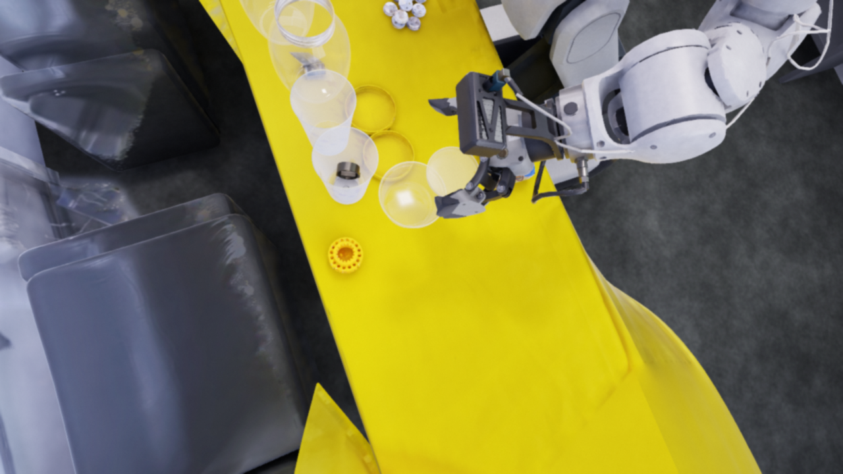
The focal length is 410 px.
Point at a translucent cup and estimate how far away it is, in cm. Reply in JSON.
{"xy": [322, 112], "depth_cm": 65.4}
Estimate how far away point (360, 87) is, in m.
0.688
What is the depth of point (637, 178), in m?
1.668
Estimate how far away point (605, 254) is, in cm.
158.2
